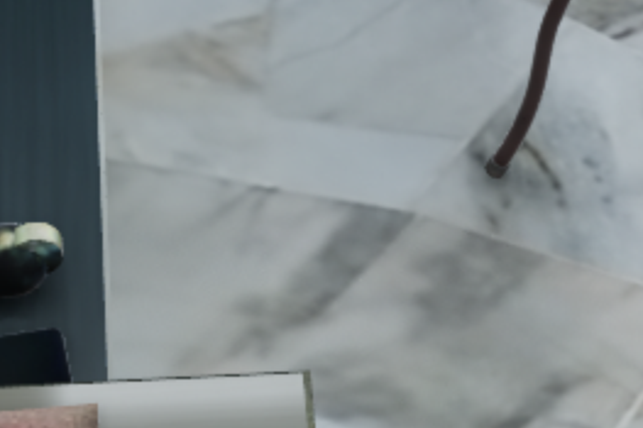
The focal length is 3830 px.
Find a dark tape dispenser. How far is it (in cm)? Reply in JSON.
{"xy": [20, 250], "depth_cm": 358.9}
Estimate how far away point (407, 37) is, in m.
4.653
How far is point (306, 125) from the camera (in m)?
4.558
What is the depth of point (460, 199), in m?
4.470
